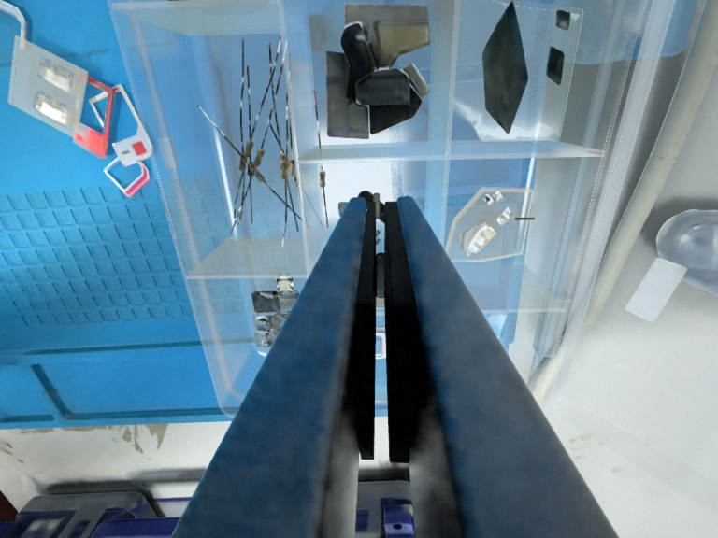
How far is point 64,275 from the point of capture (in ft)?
0.519

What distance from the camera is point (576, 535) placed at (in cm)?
1.8

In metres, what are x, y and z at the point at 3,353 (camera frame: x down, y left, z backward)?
(0.043, 0.181, -0.178)

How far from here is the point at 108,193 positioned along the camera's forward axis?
0.465 feet

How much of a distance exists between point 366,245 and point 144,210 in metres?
0.123

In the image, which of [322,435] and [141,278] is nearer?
[322,435]

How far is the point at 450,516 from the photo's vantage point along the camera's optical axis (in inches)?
0.87

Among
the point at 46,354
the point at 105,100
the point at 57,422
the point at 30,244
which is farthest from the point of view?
the point at 57,422

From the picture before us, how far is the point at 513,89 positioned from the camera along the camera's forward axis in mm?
100

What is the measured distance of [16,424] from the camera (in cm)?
19.7

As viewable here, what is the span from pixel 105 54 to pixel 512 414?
0.524ft

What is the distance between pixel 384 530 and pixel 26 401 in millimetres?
208

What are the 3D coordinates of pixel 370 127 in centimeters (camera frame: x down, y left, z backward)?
(-4.5, -0.4, -11.0)

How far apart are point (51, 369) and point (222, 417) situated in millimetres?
92

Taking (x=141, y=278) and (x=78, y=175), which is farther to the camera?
(x=141, y=278)

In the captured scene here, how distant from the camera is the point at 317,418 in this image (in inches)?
1.00

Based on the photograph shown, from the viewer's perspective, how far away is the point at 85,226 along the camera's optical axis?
0.147 metres
